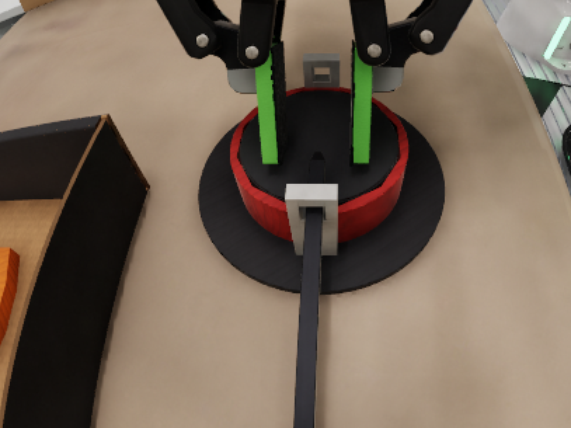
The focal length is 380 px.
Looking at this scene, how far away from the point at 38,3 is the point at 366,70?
0.570 m

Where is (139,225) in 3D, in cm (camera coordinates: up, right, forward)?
(-0.5, -7.6, 19.1)

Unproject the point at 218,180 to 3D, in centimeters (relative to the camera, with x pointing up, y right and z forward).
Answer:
(1.7, -3.4, 19.4)

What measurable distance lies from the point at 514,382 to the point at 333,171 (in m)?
0.116

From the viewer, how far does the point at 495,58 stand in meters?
0.243

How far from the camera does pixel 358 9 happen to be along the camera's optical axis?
11.5 centimetres

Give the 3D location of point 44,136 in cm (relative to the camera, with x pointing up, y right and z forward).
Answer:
(3.9, -11.8, 16.1)

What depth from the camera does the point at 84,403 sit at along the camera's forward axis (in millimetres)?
134

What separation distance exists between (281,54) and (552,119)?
39.6 cm

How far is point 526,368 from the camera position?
0.418ft

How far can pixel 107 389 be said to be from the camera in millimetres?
145

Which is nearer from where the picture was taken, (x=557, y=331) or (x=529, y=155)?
(x=557, y=331)

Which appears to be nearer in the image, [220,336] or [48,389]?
[48,389]

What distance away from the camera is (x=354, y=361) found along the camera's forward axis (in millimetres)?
141

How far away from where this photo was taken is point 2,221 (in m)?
0.205

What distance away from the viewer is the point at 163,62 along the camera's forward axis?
275 mm

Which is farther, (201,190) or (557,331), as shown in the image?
(201,190)

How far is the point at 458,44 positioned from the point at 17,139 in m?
0.296

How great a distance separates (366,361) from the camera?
14.1 cm

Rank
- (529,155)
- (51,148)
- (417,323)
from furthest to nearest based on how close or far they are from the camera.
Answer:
(529,155), (51,148), (417,323)

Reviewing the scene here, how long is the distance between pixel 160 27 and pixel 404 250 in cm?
29.3

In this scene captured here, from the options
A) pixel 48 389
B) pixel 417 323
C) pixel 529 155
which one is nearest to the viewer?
pixel 48 389

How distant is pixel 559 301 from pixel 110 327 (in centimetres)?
20.8
